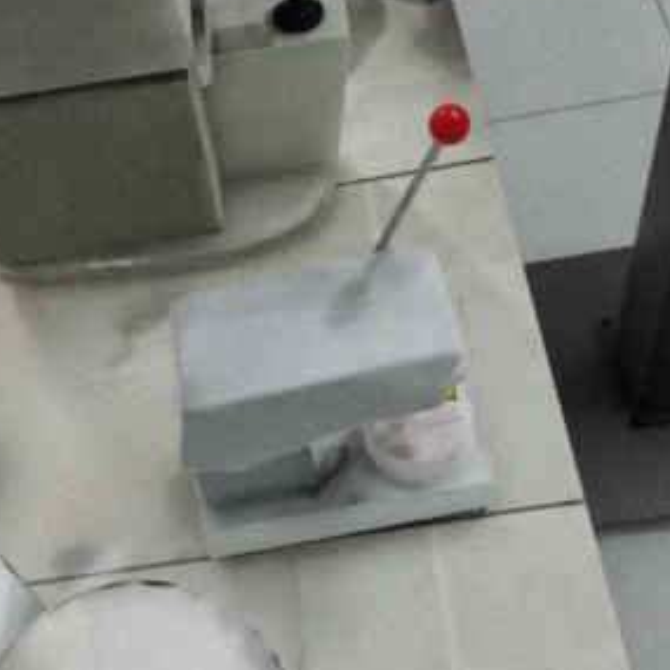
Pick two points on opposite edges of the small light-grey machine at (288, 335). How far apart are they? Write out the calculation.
True span ≈ 15.2 cm
Endpoints: (169, 344), (455, 323)
Span in pixels = √((455 − 169)² + (344 − 323)²) = 287 px
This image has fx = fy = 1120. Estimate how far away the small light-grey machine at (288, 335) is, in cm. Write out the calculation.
Depth = focal length × true span ÷ span in pixels = 1120 × 15.2 ÷ 287 = 59.3 cm
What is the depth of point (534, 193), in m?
1.98
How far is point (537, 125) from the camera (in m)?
2.06
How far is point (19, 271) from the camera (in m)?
0.88
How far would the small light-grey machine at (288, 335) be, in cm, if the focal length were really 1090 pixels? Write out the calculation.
Depth = focal length × true span ÷ span in pixels = 1090 × 15.2 ÷ 287 = 57.7 cm
